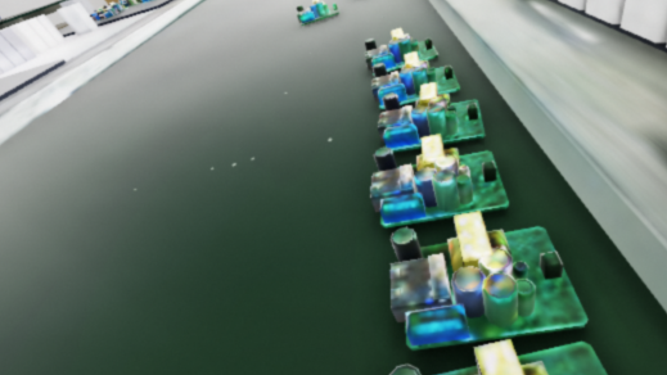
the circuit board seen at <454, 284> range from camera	73 millimetres
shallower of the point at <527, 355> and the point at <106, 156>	the point at <527, 355>
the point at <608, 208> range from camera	78 millimetres
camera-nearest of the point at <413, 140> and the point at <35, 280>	the point at <413, 140>
